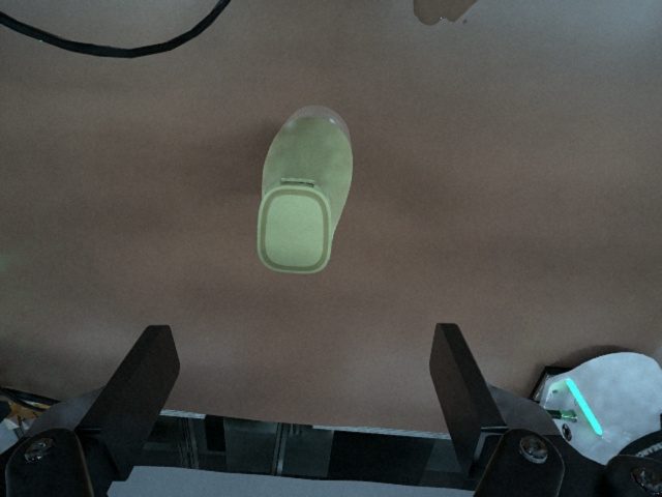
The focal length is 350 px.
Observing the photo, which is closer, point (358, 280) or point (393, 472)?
point (358, 280)

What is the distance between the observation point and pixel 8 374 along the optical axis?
57.0cm

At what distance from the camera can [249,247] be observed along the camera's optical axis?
0.450 meters

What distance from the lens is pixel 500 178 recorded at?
0.401 meters

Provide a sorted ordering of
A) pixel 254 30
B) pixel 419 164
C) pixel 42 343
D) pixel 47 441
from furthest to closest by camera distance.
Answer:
pixel 42 343, pixel 419 164, pixel 254 30, pixel 47 441

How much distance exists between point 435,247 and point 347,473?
66.21 inches

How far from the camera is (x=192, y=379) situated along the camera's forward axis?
0.567 meters

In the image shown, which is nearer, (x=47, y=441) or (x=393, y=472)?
(x=47, y=441)

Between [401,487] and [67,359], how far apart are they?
3.493 feet

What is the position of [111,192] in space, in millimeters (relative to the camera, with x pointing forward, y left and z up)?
(418, 261, 67)

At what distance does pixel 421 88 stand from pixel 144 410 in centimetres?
36.3

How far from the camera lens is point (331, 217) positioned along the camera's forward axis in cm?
18.2

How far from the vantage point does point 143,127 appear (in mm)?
382

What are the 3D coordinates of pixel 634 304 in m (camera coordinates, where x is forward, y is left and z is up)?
(0.481, -0.415, -0.077)

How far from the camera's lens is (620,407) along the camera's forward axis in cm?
44.7

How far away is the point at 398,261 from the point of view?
456 mm

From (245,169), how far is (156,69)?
0.128 metres
